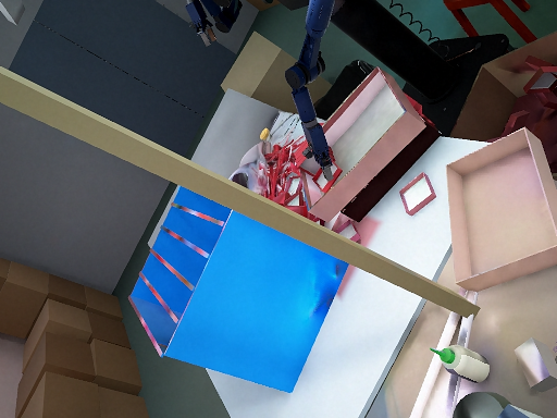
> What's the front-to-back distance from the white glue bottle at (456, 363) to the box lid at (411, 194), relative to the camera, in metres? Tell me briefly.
About 0.44 m.
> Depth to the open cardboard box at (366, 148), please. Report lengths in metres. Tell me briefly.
1.49 m, roughly.
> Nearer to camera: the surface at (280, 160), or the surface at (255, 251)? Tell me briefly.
The surface at (255, 251), I think.
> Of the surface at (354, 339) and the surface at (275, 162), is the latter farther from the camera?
yes
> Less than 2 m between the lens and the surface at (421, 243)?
yes
